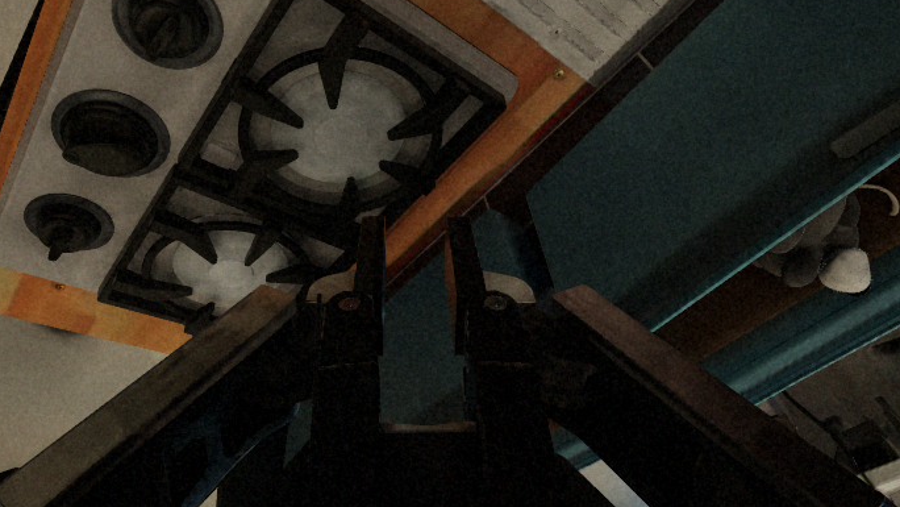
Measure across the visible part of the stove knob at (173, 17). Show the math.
Actual size ≈ 3.4 cm
Edge pixels: (134, 37), (200, 4)
Apparent size = √((200 − 134)² + (37 − 4)²) = 74 px
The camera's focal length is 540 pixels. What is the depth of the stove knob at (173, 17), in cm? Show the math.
Depth = focal length × actual size / apparent size = 540 × 3.4 / 74 = 24.8 cm
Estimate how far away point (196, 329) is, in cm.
40.3
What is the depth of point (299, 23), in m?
0.273
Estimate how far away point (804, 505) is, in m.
0.081
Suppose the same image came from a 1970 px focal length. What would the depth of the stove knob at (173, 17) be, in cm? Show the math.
Depth = focal length × actual size / apparent size = 1970 × 3.4 / 74 = 90.5 cm
